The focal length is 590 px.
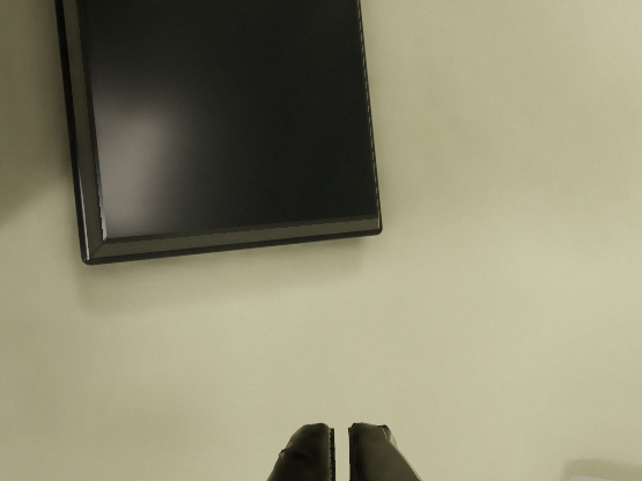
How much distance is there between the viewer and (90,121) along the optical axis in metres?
0.189

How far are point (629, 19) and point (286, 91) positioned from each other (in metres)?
0.219

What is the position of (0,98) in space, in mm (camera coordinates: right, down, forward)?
(-111, -49, 206)

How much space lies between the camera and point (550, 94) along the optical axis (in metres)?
0.297

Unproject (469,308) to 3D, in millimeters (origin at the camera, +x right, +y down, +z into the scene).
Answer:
(69, 32, 276)

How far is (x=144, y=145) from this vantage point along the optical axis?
19.4 cm

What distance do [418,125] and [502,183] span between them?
5.3cm

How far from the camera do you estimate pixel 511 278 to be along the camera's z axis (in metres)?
0.286

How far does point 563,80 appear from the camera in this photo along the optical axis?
30.1 centimetres

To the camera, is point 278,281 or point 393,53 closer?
point 278,281

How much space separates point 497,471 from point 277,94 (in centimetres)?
20.2

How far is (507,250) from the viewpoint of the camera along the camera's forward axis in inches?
11.22

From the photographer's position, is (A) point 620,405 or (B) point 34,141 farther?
(A) point 620,405

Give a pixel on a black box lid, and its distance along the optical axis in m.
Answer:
[182,147], 0.199 m

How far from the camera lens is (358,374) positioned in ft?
0.834

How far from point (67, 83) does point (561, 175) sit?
0.231 meters

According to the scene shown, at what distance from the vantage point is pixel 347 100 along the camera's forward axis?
22.2 cm

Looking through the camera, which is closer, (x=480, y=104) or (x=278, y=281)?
(x=278, y=281)
